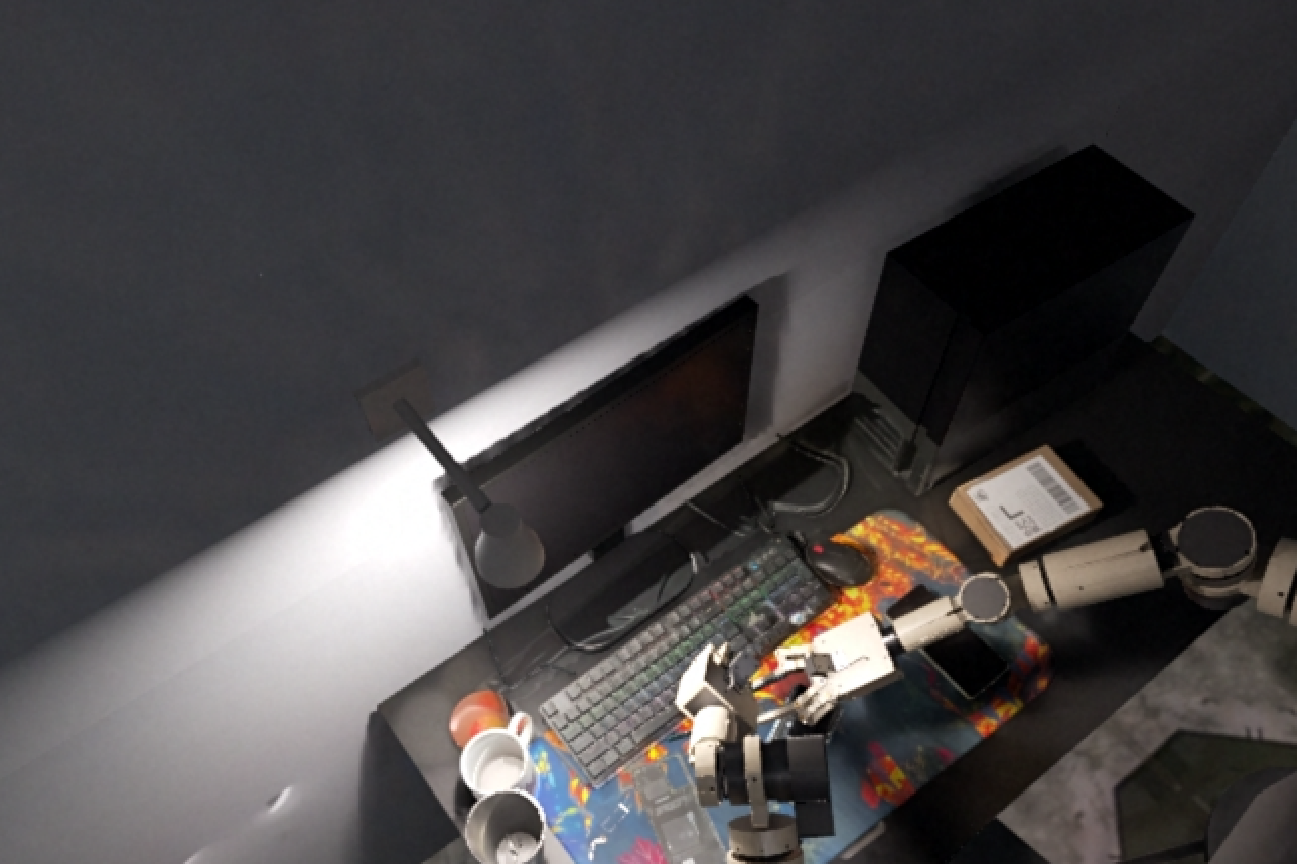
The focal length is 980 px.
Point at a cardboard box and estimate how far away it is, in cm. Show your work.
Pixel: (1016, 518)
Opposite edges: (971, 531), (1079, 477)
Size in the image = sqrt((1079 - 971)**2 + (531 - 477)**2) = 121 px
Real size ~ 18.2 cm
Depth = focal length * real size / size in the image = 980 * 18.2 / 121 = 147.4 cm
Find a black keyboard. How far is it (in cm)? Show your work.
Pixel: (764, 621)
Opposite edges: (566, 747), (809, 564)
Size in the image = sqrt((809 - 566)**2 + (747 - 564)**2) = 304 px
Real size ~ 43.1 cm
Depth = focal length * real size / size in the image = 980 * 43.1 / 304 = 138.9 cm
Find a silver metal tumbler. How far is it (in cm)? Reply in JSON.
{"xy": [488, 818], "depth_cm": 119.5}
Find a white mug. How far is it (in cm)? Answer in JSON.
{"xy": [502, 766], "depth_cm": 130.7}
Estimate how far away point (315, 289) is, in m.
0.83
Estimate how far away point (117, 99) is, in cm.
62.8
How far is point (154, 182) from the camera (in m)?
0.68
